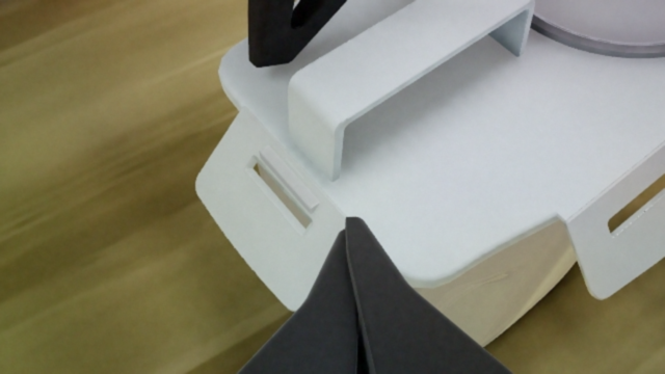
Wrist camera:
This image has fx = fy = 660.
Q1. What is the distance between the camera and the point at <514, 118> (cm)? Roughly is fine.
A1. 18 cm

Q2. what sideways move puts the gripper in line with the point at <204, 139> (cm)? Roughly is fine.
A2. 8 cm left

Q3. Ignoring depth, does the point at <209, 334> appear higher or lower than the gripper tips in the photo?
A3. lower

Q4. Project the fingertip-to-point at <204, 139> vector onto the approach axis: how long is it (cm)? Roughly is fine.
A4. 22 cm

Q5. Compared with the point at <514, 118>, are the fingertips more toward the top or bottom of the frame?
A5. bottom

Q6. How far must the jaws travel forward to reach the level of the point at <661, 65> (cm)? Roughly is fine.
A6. 8 cm

